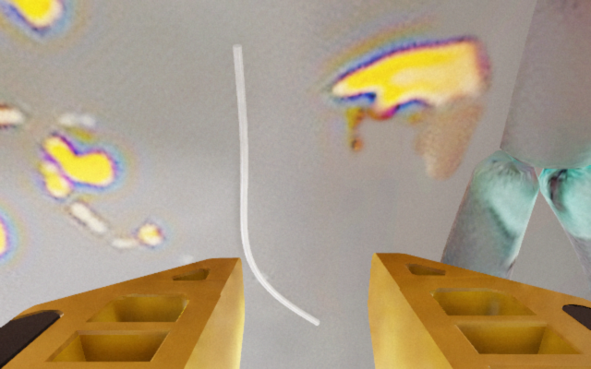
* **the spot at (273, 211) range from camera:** 13.3 cm
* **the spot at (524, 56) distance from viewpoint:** 10.4 cm
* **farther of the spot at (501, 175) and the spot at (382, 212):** The spot at (382, 212)
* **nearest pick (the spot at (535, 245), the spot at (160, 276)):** The spot at (160, 276)
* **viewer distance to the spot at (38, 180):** 12.4 cm
